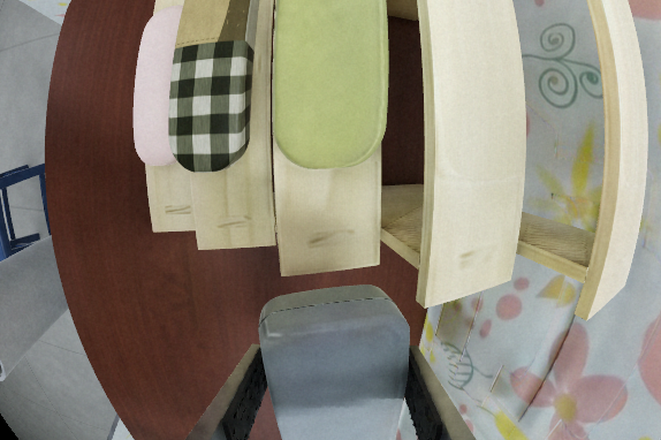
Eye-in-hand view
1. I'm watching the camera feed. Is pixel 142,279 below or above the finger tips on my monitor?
above
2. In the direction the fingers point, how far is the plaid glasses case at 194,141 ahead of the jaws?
approximately 5.7 cm
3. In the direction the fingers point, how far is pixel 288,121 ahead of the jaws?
approximately 1.7 cm
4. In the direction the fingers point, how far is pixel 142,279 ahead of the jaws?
approximately 19.0 cm
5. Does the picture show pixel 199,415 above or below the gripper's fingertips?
below
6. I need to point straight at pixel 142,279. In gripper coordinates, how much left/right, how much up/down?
left: 26.5 cm / down: 3.6 cm
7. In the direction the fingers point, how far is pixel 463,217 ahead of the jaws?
approximately 1.7 cm
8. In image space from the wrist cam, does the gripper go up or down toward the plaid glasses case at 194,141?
up
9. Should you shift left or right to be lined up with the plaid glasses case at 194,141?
left
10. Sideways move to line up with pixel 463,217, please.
right: 6.4 cm
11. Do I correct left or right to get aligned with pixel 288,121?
left
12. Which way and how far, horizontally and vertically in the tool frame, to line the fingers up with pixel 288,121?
left: 2.2 cm / up: 11.6 cm
